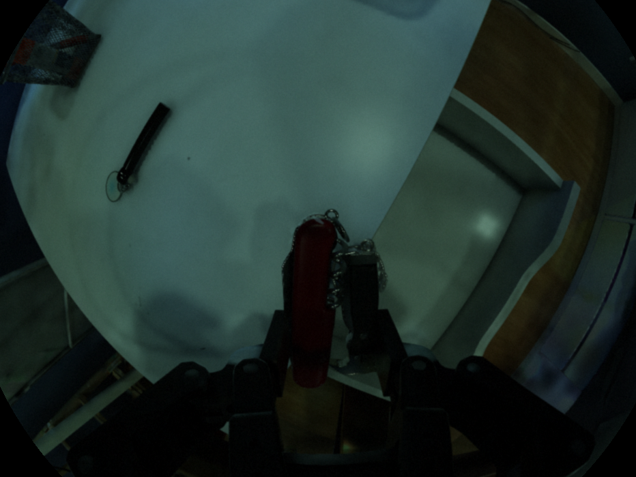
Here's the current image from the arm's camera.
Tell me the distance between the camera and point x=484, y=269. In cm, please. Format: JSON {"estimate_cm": 26.7}
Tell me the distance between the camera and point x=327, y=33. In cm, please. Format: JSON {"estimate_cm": 11.9}
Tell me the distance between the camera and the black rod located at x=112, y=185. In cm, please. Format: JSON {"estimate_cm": 15.4}
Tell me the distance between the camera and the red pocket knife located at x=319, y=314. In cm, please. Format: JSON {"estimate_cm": 10.0}
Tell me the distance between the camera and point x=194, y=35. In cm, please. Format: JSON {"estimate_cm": 12.8}
